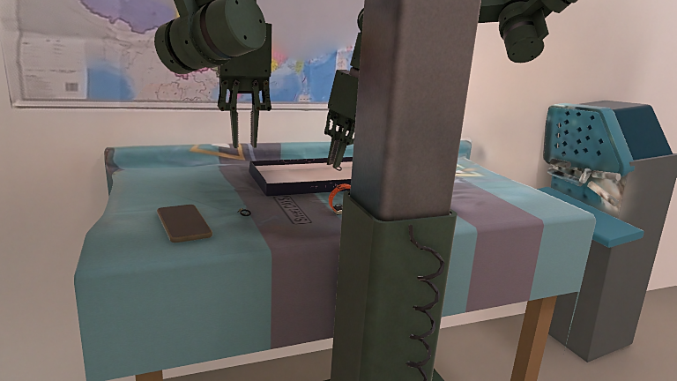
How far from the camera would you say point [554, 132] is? 1.72 m or so.
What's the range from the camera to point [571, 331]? I'd estimate 1.84 m.
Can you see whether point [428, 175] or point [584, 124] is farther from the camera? Point [584, 124].
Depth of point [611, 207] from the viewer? Point [611, 207] sits about 1.61 m away.
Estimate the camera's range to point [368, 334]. The camera is 0.78 m from point [368, 334].
